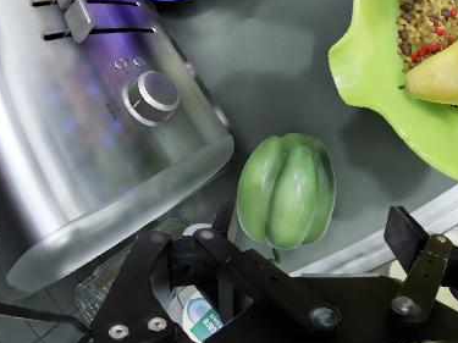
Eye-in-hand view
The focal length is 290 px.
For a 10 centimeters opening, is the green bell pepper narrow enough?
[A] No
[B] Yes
[B]
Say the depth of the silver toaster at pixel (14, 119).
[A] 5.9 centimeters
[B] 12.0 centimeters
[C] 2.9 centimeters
[B]
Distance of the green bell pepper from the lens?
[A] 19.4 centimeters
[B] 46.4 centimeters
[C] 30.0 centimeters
[A]
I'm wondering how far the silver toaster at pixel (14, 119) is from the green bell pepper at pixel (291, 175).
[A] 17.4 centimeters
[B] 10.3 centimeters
[A]
